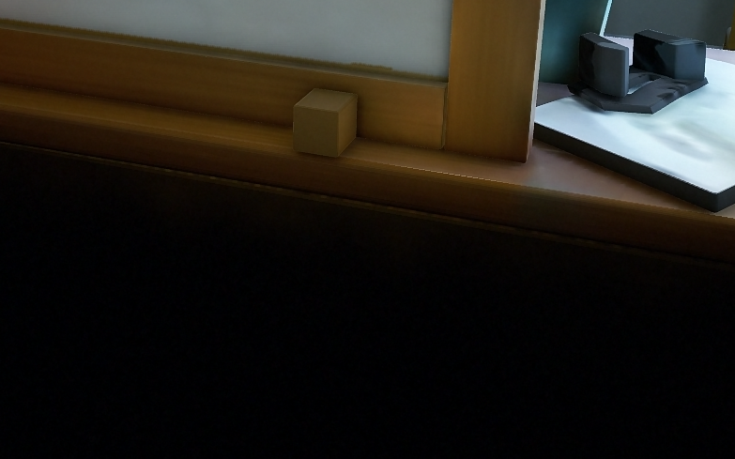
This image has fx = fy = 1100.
Please give distance of the white board at column 657, row 132 from the point at column 630, row 225.

13.1 centimetres

Estimate how far from the lens the white board at column 657, row 132 is.

93.0 centimetres

Please tell me the depth of the point at column 682, row 71 as seen from the camera.

103.4 centimetres

Is the point at column 376, row 310 more than 49 centimetres from where the picture was taken? Answer yes or no.

yes

Give me the range from the camera to the point at column 630, row 225.

83.7 centimetres

Using depth, how far is the point at column 448, row 35 from the point at column 682, row 71?

26.9 centimetres

What depth does the camera see the point at column 576, row 163 at?

90.5 centimetres

